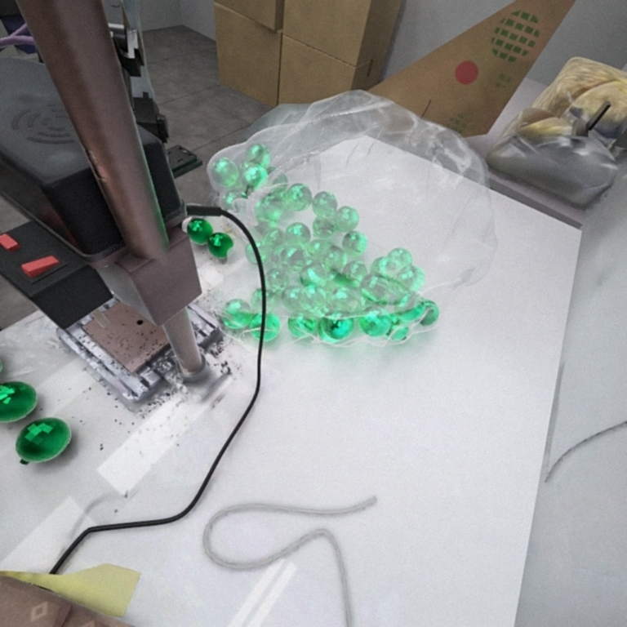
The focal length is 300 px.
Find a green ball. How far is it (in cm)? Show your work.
Location: (225, 242)
Opposite edges: (213, 255), (226, 233)
Apparent size = sqrt((226 - 213)^2 + (255 - 233)^2) = 26 px
Physical size: about 4.8 cm
Depth = focal length * physical size / apparent size = 300 * 4.8 / 26 = 55.4 cm
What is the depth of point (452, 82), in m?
0.87
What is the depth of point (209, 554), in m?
0.35
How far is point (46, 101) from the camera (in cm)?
19.8
